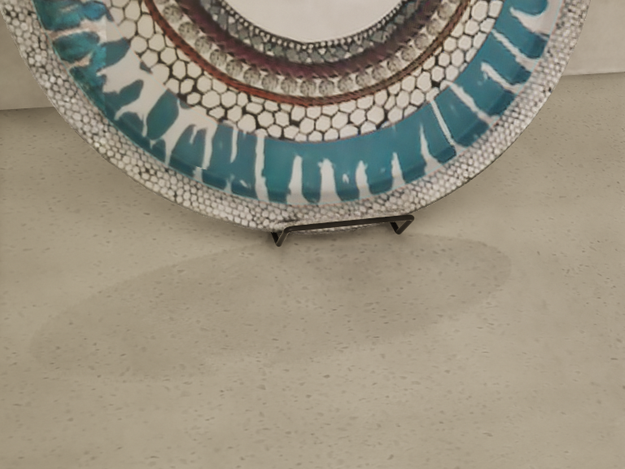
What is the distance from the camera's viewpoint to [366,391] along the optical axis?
22.88 inches

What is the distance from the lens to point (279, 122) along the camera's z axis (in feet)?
2.228

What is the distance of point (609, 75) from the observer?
3.022 feet

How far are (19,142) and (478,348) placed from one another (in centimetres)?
38.0

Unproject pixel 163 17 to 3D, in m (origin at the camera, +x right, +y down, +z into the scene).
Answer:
(-0.098, -0.144, 0.648)

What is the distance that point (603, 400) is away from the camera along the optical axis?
594mm

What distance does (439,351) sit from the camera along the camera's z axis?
61.3 centimetres

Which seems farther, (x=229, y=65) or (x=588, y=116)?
(x=588, y=116)

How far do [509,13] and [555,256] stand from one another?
182 mm

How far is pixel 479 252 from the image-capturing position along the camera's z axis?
2.277ft

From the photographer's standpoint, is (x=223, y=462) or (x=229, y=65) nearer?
(x=223, y=462)

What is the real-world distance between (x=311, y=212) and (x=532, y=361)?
0.183 metres

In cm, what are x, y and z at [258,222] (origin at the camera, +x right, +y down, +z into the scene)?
(-3.7, -0.8, 67.2)

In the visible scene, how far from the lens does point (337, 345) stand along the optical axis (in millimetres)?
608

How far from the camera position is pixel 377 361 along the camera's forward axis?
601mm

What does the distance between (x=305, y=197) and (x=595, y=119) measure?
0.311 meters

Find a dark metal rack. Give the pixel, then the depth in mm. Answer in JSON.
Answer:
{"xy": [351, 222], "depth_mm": 655}

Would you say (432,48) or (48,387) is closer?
(48,387)
